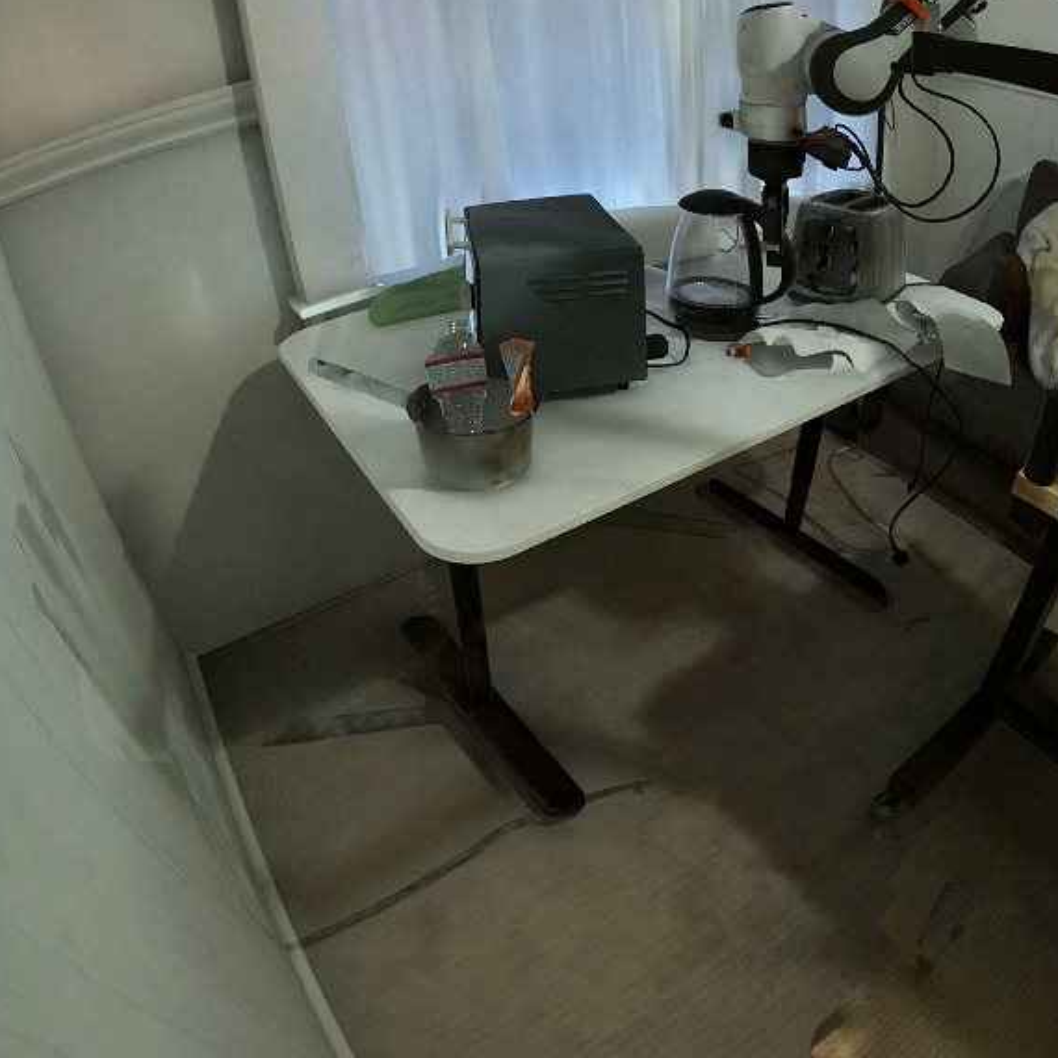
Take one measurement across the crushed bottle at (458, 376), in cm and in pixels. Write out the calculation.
Real span ≈ 6.8 cm
Endpoints: (427, 380), (485, 374)
Apparent span = √((485 − 427)² + (380 − 374)²) = 58 px
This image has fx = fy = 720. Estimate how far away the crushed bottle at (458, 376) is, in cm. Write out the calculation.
Depth = focal length × real span ÷ apparent span = 720 × 6.8 ÷ 58 = 84.4 cm
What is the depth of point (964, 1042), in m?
0.781
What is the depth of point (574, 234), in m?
0.892
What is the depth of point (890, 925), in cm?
98.1
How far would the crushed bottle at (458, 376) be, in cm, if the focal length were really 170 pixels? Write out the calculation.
Depth = focal length × real span ÷ apparent span = 170 × 6.8 ÷ 58 = 19.9 cm
